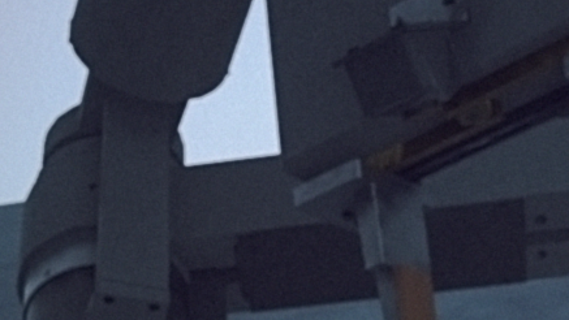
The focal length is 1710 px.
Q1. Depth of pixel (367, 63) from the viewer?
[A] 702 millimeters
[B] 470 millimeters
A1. [B] 470 millimeters

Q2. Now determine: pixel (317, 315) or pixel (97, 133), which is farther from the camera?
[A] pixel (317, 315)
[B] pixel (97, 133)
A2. [A] pixel (317, 315)

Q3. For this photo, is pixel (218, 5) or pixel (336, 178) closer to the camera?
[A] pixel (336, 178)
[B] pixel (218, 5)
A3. [A] pixel (336, 178)

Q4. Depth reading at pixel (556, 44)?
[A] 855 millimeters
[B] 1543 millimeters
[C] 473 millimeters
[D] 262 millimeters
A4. [C] 473 millimeters

